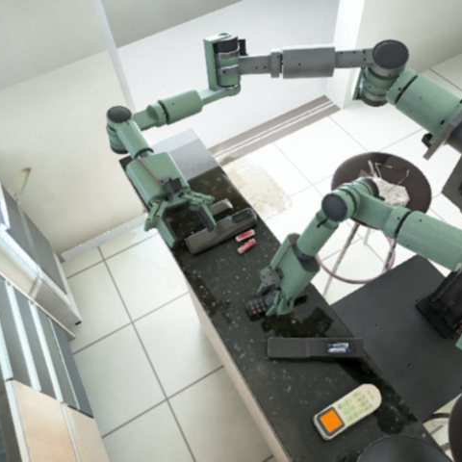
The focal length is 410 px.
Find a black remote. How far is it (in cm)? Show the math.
Position in the image: (302, 346)
Opposite edges: (267, 349), (364, 349)
Span in the image = 364 - 267 = 97 px
Real span ≈ 20.9 cm
Distance = focal length · real span / span in the image = 410 · 20.9 / 97 = 88.3 cm
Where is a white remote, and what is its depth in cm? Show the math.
Position in the image: (347, 417)
Opposite edges: (318, 429), (379, 390)
Span in the image = √((379 - 318)² + (429 - 390)²) = 72 px
Real span ≈ 14.7 cm
Distance = focal length · real span / span in the image = 410 · 14.7 / 72 = 83.7 cm
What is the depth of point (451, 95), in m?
0.92
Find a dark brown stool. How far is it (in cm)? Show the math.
Position in the image: (418, 186)
Opposite edges: (338, 166), (431, 190)
Span in the image = √((431 - 338)² + (190 - 166)²) = 96 px
Real span ≈ 37.4 cm
Distance = focal length · real span / span in the image = 410 · 37.4 / 96 = 159.7 cm
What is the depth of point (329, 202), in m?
0.71
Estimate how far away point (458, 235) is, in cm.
60.0
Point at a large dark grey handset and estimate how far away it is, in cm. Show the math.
Position in the image: (192, 241)
Opposite edges: (188, 247), (255, 214)
Span in the image = √((255 - 188)² + (247 - 214)²) = 75 px
Real span ≈ 19.8 cm
Distance = focal length · real span / span in the image = 410 · 19.8 / 75 = 108.2 cm
